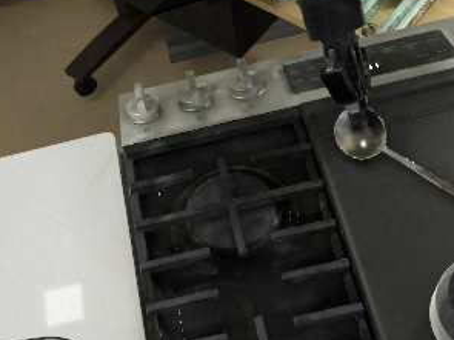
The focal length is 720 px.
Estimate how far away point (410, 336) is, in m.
0.797
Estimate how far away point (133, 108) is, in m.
1.056
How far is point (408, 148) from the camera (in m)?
0.934
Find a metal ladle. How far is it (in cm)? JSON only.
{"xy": [373, 139], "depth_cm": 92.7}
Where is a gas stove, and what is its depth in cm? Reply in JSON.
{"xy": [239, 125], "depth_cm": 99.2}
